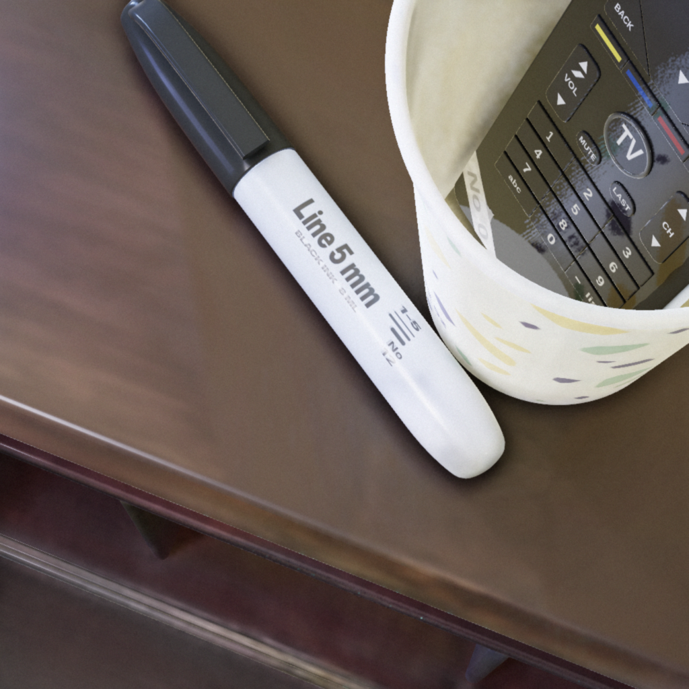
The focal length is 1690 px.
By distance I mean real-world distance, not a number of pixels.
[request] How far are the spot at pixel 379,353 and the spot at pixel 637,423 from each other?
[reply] 2.5 inches.
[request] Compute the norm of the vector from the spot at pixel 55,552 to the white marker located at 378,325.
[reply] 11.3 inches.
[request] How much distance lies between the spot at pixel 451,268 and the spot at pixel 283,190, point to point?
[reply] 3.0 inches.
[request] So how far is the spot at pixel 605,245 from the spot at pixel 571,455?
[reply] 2.5 inches.
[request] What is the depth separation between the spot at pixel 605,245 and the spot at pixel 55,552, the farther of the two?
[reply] 11.3 inches.
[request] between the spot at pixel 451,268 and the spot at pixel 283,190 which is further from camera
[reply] The spot at pixel 283,190.
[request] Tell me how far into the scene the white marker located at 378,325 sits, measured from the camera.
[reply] 14.6 inches.
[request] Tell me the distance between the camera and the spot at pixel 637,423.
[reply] 15.2 inches.
